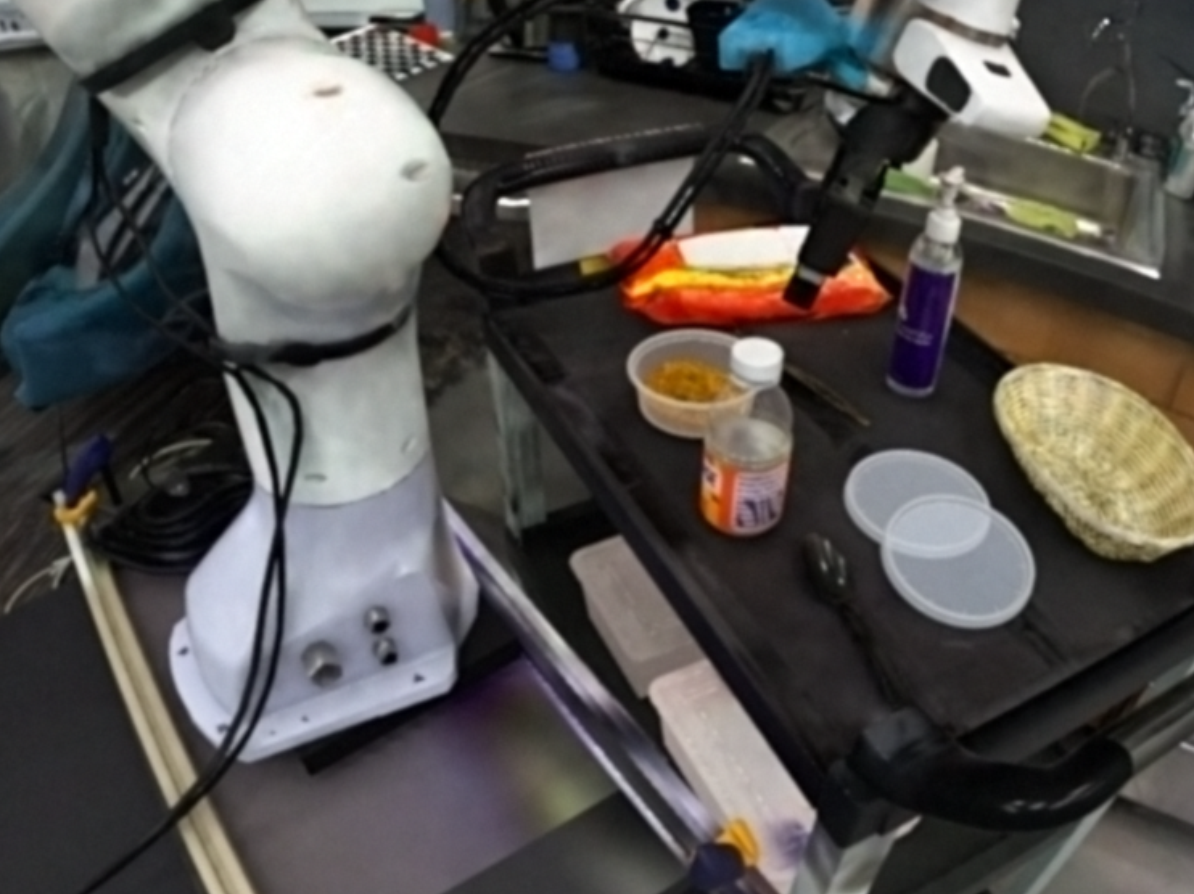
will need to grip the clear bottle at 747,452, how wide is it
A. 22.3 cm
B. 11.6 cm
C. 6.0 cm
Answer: C
